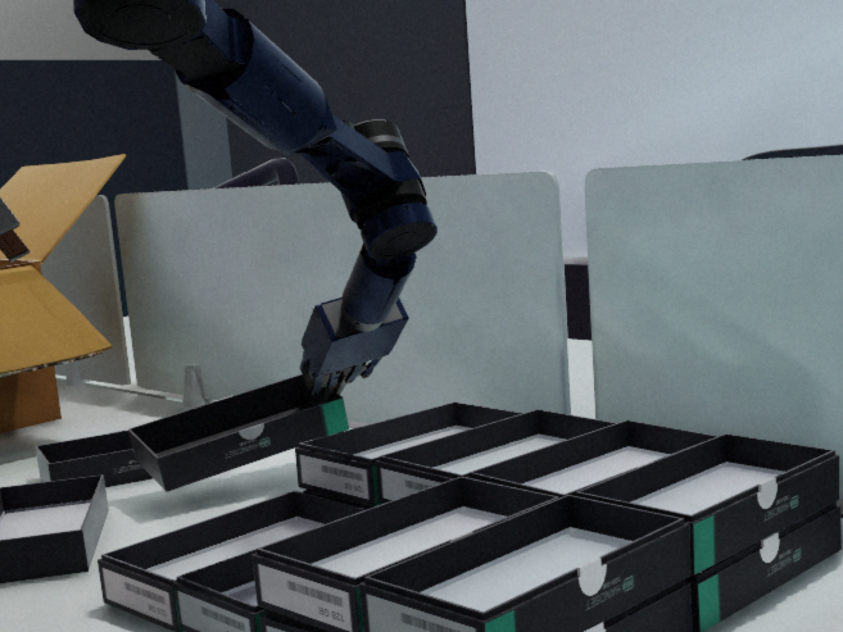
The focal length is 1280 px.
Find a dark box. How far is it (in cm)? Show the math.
Location: (284, 422)
Edges: (138, 463), (342, 397)
Size in the image = sqrt((342 - 138)^2 + (463 - 397)^2) = 214 px
Actual size: about 21.6 cm
Distance from the camera = focal length * actual size / size in the image = 1280 * 21.6 / 214 = 129.2 cm
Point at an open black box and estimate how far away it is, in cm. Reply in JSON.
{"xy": [525, 612], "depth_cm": 73.3}
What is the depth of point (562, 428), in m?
1.181
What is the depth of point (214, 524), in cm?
108.3
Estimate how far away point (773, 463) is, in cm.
102.7
